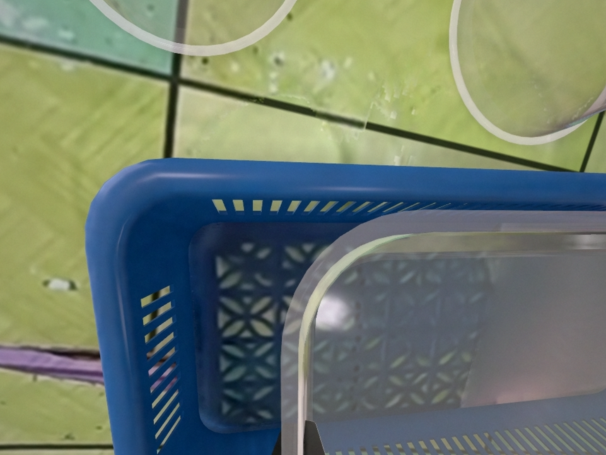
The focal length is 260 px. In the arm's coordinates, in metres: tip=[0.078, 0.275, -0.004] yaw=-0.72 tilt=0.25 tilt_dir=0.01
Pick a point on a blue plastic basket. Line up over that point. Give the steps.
Blue plastic basket: at (141, 255)
Where the gripper would land: (281, 350)
Gap right in the picture: about -0.054 m
Gap up in the picture: about 0.060 m
Picture right, in the arm's axes = (cos(yaw), sin(yaw)) = (cos(-0.72), sin(-0.72)) = (0.752, -0.659)
Picture up, in the arm's axes = (-sin(yaw), cos(yaw)) = (0.659, 0.752)
Move = gap right * picture right + gap up * picture up = -0.054 * (0.752, -0.659) + 0.060 * (0.659, 0.752) = (-0.001, 0.081) m
Goal = tip + move = (0.078, 0.275) + (-0.001, 0.081) = (0.077, 0.356) m
Distance to move = sqrt((-0.001)^2 + 0.081^2) = 0.081 m
Lined up before the move (within 0.02 m)? 0.081 >= 0.02, so no
